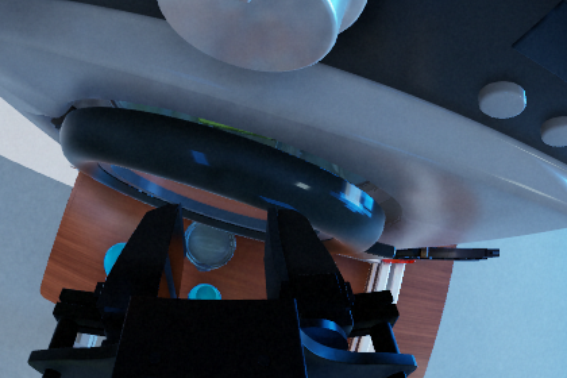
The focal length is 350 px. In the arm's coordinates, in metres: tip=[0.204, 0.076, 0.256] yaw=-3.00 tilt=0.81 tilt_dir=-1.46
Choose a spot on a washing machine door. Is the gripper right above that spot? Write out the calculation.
Washing machine door: pixel (128, 162)
Spot straight below the gripper: (220, 245)
Error right in the image ~ -0.045 m
Error up in the image ~ 0.031 m
Image right, in the arm's axes = (cos(yaw), sin(yaw)) = (cos(-3.00), sin(-3.00)) = (-0.990, -0.141)
Image up, in the arm's axes = (-sin(yaw), cos(yaw)) = (0.141, -0.990)
Move = error right * image right + error up * image up = -0.045 * (-0.990, -0.141) + 0.031 * (0.141, -0.990) = (0.049, -0.024) m
New position = tip + move = (0.204, 0.076) + (0.049, -0.024) = (0.253, 0.052) m
Length of the move = sqrt(0.049**2 + (-0.024)**2) = 0.055 m
Lined up (within 0.02 m)? 0.055 >= 0.02, so no
